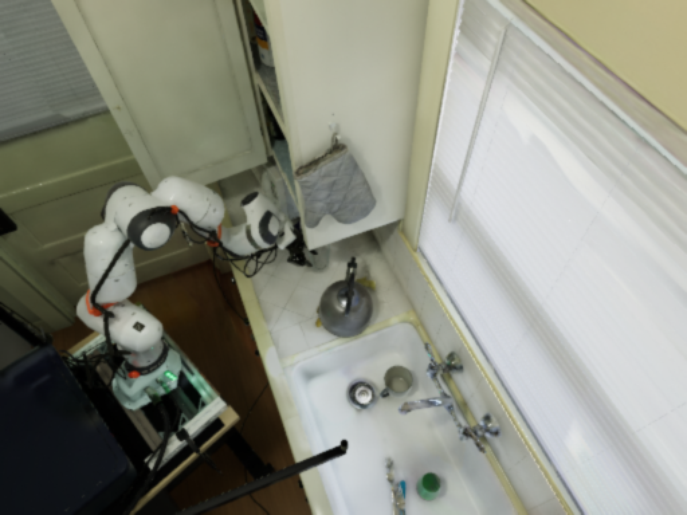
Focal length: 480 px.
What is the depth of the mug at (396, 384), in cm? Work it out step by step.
True size ≈ 11.2 cm
Edges: (394, 396), (401, 366)
Size in the image = √((401 - 394)² + (396 - 366)²) = 31 px
Depth = focal length × true size / size in the image = 480 × 11.2 / 31 = 173.4 cm
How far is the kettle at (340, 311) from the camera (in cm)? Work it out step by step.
True size ≈ 20.0 cm
Edges: (322, 324), (370, 292)
Size in the image = √((370 - 322)² + (324 - 292)²) = 58 px
Depth = focal length × true size / size in the image = 480 × 20.0 / 58 = 165.5 cm
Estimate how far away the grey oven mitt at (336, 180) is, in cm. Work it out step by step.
True size ≈ 16.3 cm
Edges: (303, 198), (360, 169)
Size in the image = √((360 - 303)² + (198 - 169)²) = 64 px
Depth = focal length × true size / size in the image = 480 × 16.3 / 64 = 122.2 cm
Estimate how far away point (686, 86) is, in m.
0.536
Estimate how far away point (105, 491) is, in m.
1.286
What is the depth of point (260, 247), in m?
1.470
